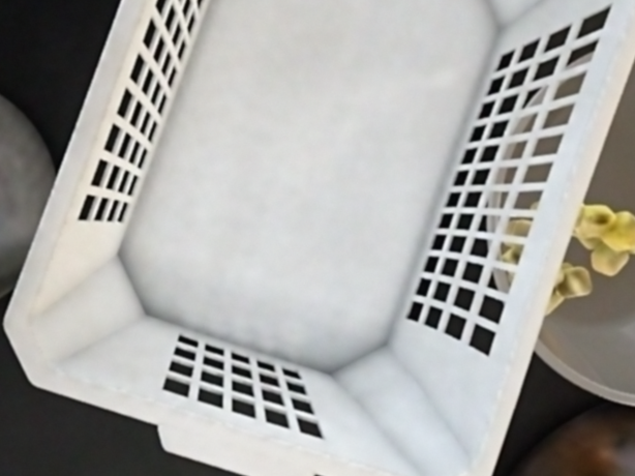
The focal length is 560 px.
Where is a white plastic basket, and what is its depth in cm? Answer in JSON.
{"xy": [326, 125], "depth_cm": 31.4}
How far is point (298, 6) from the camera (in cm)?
31.1
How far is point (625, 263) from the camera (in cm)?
32.5
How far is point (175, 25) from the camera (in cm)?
25.2
